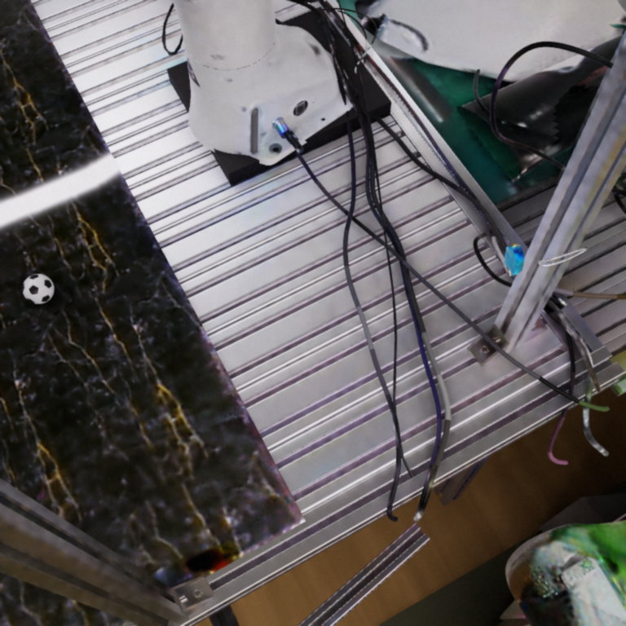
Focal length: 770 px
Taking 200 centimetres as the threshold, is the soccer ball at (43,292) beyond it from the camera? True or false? False.
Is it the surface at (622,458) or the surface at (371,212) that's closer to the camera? The surface at (371,212).
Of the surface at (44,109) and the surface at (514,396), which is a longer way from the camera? The surface at (44,109).
